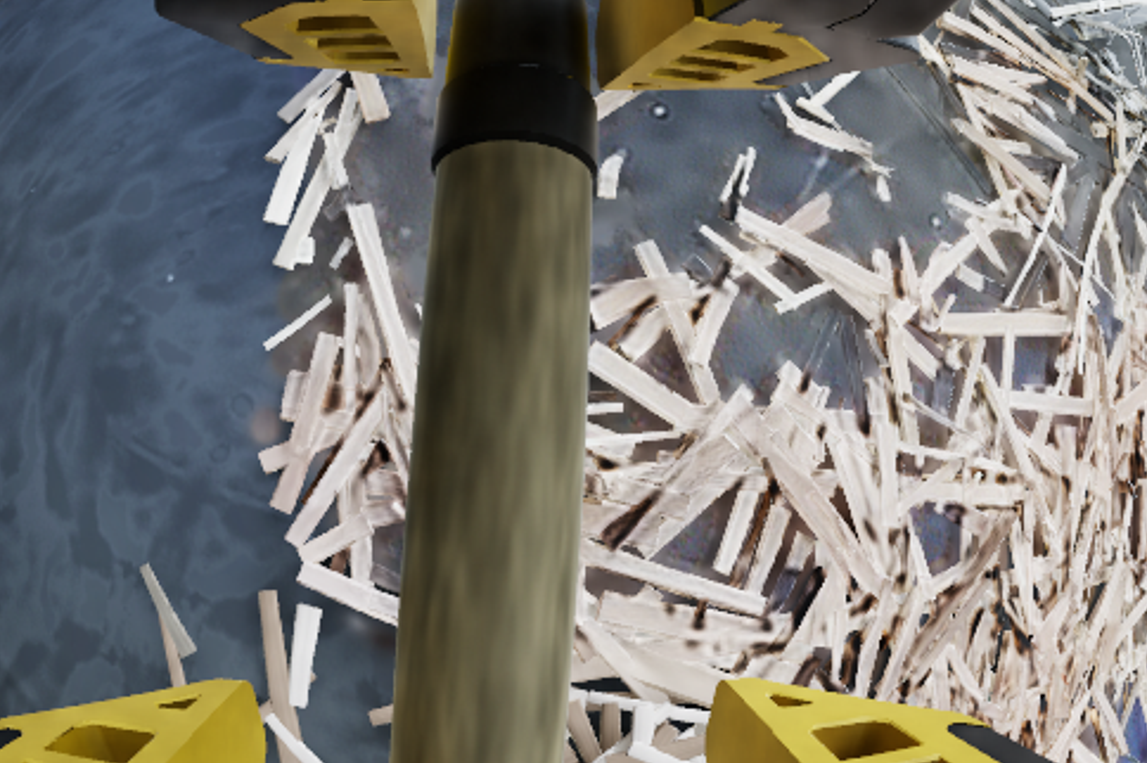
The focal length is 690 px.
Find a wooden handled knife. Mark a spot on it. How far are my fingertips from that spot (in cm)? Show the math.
Where the fingertips would meet: at (485, 711), depth ≈ 9.1 cm
Wooden handled knife: at (529, 221), depth ≈ 9.5 cm
Ahead = object depth - fingertip depth = 9.5 - 9.1 = 0.4 cm
Right of the fingertips ≈ 0.6 cm
Down from the fingertips ≈ -6.9 cm
Straight-line distance = √(ahead² + right² + down²) = √(0.4² + 0.6² + (-6.9)²) = 6.9 cm
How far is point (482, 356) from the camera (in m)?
0.09
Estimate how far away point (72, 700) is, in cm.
24.4
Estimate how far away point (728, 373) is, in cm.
25.6
